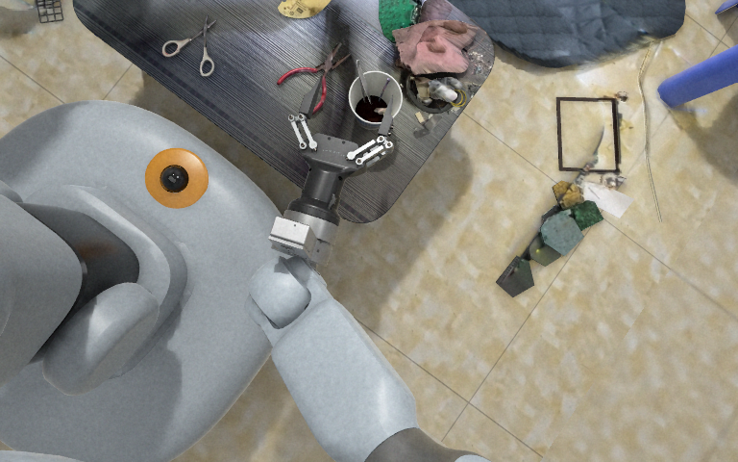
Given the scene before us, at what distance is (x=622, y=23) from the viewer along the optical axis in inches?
42.45

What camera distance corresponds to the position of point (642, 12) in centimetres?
108.3

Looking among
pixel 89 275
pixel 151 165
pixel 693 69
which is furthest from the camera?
pixel 693 69

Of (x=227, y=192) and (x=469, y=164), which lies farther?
(x=469, y=164)

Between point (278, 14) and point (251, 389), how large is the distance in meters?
0.721

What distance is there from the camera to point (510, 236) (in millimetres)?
1079

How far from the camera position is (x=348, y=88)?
806 mm

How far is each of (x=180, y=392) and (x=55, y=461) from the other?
1.770 feet

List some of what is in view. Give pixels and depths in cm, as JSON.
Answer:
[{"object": "pale blue-green slab", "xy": [558, 230], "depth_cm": 107.5}, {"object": "pink rag", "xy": [428, 43], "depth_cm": 78.4}, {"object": "red-handled pliers", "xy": [329, 60], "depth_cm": 80.0}, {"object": "blue plastic stool", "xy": [702, 85], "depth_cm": 101.3}, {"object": "dark grey pentagonal plate", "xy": [512, 275], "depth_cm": 107.1}, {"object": "dark green slab", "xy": [589, 218], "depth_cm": 108.6}]

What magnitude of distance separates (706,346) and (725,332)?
0.056 metres

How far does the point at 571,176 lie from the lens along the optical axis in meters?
1.095

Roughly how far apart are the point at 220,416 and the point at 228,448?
0.266 metres

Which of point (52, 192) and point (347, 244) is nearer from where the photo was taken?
point (52, 192)

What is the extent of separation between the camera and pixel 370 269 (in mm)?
1056

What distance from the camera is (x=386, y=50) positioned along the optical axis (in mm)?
814

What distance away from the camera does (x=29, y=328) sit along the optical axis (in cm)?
44.5

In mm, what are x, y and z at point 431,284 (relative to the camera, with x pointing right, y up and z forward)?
(135, -115, 1063)

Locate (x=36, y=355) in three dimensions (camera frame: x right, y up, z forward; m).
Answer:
(-0.364, -0.136, 0.540)
